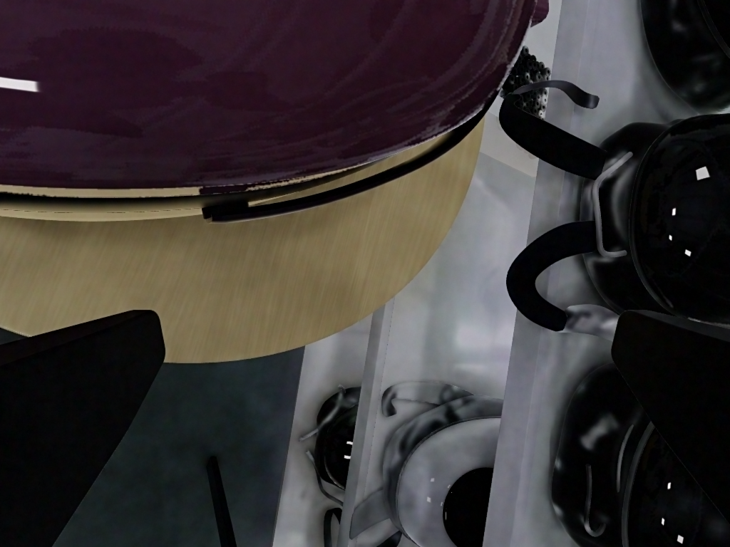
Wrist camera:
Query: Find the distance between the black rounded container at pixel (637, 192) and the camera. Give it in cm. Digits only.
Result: 50.7
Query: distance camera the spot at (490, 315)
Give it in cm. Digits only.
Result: 106.5
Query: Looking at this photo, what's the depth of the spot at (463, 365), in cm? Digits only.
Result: 101.8
